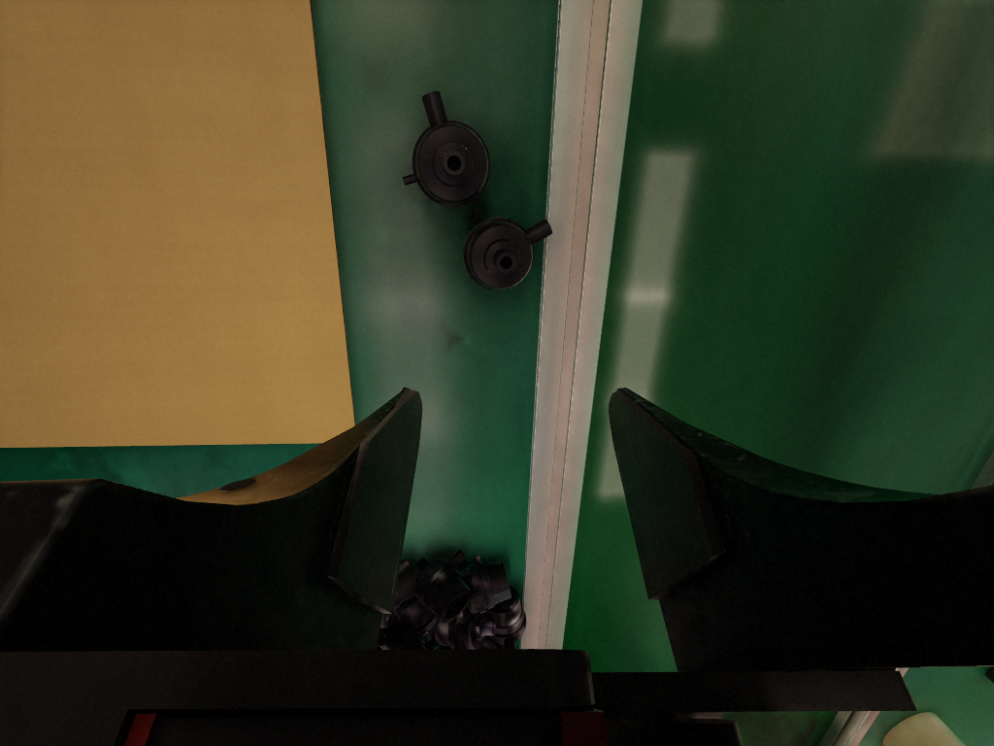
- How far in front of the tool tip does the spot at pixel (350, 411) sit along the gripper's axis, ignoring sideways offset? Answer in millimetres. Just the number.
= 55
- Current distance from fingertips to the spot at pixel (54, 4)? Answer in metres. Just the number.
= 0.243
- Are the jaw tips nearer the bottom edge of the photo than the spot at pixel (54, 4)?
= yes
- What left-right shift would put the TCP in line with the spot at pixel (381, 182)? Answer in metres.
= left by 0.064
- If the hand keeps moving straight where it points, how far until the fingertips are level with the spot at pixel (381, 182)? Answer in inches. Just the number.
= 5.0
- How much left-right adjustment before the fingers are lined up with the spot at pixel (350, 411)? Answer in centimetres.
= left by 9.7
